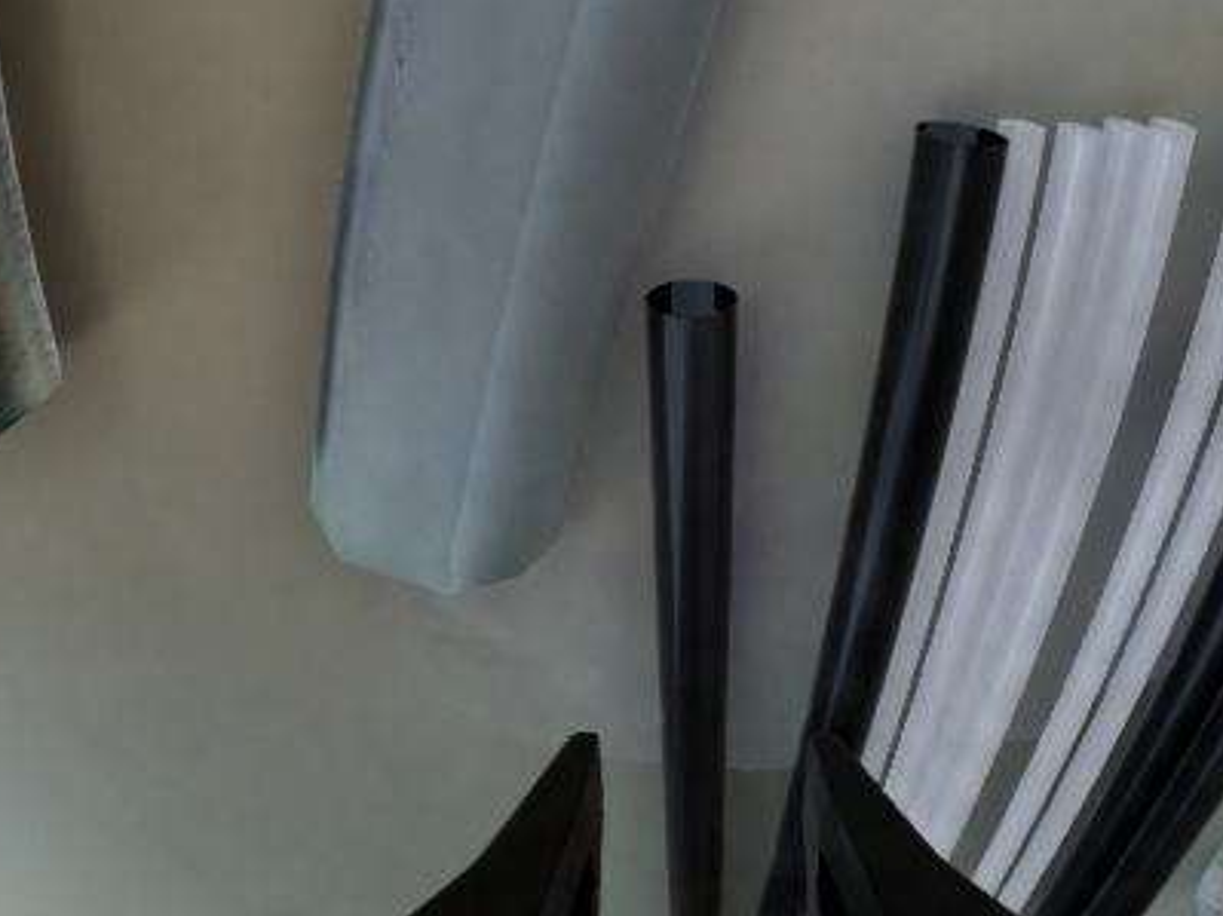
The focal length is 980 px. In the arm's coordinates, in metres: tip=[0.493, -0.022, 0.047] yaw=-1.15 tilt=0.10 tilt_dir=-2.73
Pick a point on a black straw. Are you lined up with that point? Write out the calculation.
Black straw: at (685, 458)
Where the gripper would land: (701, 634)
Error right in the image ≈ -0.003 m
Error up in the image ≈ 0.031 m
Image right, in the arm's axes = (cos(yaw), sin(yaw)) = (cos(-1.15), sin(-1.15)) = (0.408, -0.913)
Image up, in the arm's axes = (-sin(yaw), cos(yaw)) = (0.913, 0.408)
Move = error right * image right + error up * image up = -0.003 * (0.408, -0.913) + 0.031 * (0.913, 0.408) = (0.027, 0.015) m
New position = tip + move = (0.493, -0.022) + (0.027, 0.015) = (0.520, -0.007) m
Length of the move = sqrt(0.027^2 + 0.015^2) = 0.031 m
Lined up (within 0.02 m)? 0.031 >= 0.02, so no
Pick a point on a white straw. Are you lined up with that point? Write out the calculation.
White straw: at (997, 500)
Where the gripper would land: (701, 634)
Error right in the image ≈ 0.041 m
Error up in the image ≈ 0.019 m
Image right, in the arm's axes = (cos(yaw), sin(yaw)) = (cos(-1.15), sin(-1.15)) = (0.408, -0.913)
Image up, in the arm's axes = (-sin(yaw), cos(yaw)) = (0.913, 0.408)
Move = error right * image right + error up * image up = 0.041 * (0.408, -0.913) + 0.019 * (0.913, 0.408) = (0.034, -0.030) m
New position = tip + move = (0.493, -0.022) + (0.034, -0.030) = (0.527, -0.052) m
Length of the move = sqrt(0.034^2 + (-0.030)^2) = 0.045 m
Lined up (within 0.02 m)? 0.045 >= 0.02, so no
